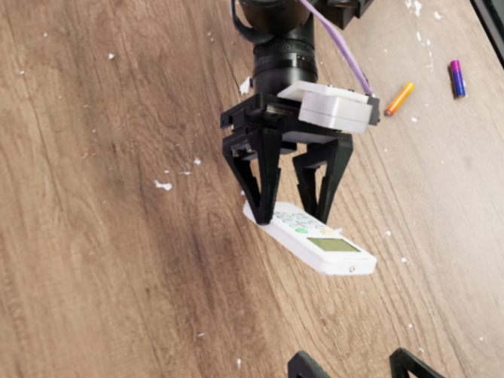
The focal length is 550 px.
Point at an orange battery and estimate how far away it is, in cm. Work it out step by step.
Location: (390, 109)
Edge pixels: (388, 113), (412, 83)
Size in the image = sqrt((412 - 388)**2 + (113 - 83)**2) = 38 px
Real size ~ 4.5 cm
Distance from the camera = focal length * real size / size in the image = 550 * 4.5 / 38 = 65.1 cm
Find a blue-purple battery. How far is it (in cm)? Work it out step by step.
Location: (454, 66)
Edge pixels: (454, 60), (461, 97)
Size in the image = sqrt((461 - 454)**2 + (97 - 60)**2) = 38 px
Real size ~ 4.5 cm
Distance from the camera = focal length * real size / size in the image = 550 * 4.5 / 38 = 65.1 cm
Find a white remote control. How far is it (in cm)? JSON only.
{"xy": [303, 235], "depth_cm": 43.1}
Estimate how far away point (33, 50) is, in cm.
65.6
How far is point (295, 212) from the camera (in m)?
0.491
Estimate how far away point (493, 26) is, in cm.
64.8
